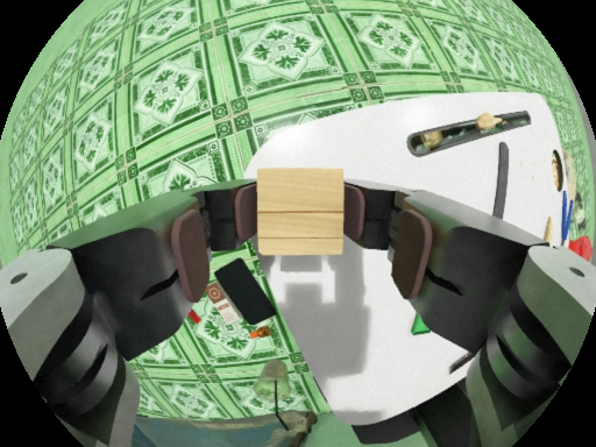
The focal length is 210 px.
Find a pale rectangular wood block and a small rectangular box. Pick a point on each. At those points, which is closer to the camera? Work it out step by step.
Pale rectangular wood block: pixel (306, 214), depth: about 11.4 cm
Small rectangular box: pixel (231, 313), depth: about 60.8 cm
Comparison: 11.4 < 60.8
Answer: pale rectangular wood block
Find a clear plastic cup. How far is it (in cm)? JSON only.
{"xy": [271, 366], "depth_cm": 60.6}
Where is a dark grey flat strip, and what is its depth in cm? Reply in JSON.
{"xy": [504, 167], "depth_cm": 23.4}
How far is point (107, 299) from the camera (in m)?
0.035
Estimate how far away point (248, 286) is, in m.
0.611
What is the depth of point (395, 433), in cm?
42.7
